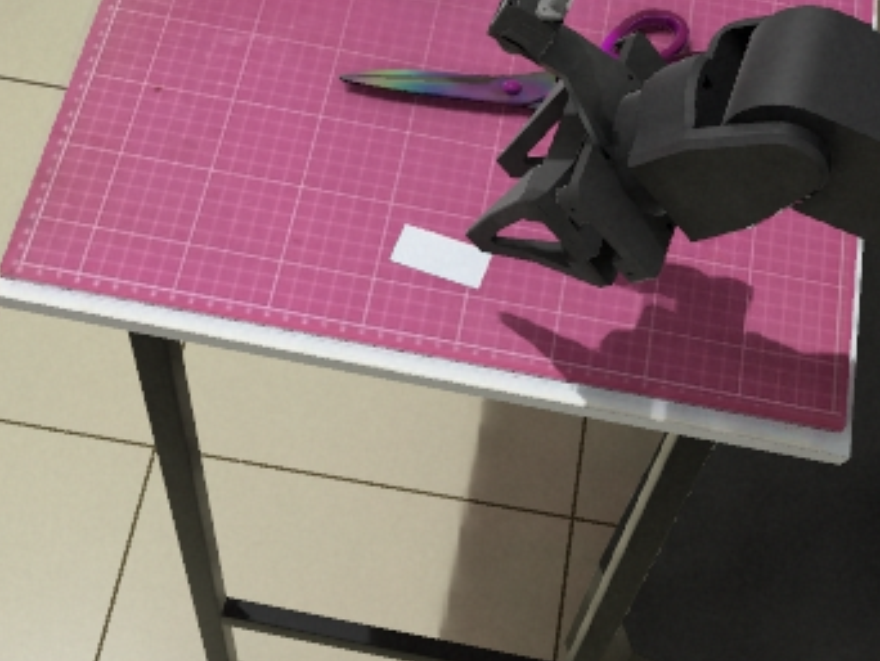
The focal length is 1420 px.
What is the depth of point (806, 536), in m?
1.29
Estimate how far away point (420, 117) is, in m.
0.80
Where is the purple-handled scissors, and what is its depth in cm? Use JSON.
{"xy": [495, 91], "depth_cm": 80.4}
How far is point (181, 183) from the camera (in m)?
0.77
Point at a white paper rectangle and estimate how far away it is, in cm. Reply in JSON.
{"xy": [472, 261], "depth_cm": 76.3}
